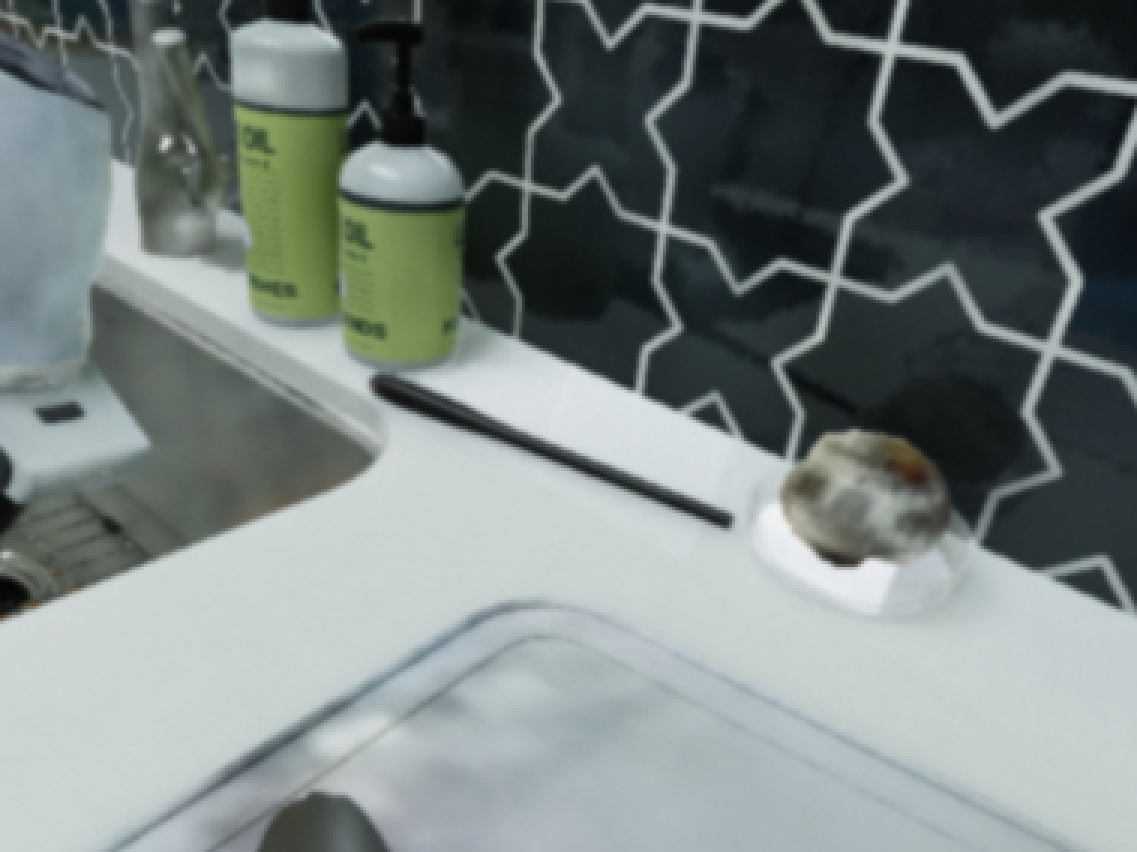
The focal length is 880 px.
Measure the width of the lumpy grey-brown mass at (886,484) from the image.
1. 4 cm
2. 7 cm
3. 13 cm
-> 2. 7 cm
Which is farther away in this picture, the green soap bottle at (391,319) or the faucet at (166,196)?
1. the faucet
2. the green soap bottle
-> 1. the faucet
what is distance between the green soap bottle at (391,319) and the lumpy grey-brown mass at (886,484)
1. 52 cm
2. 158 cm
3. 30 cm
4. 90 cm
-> 3. 30 cm
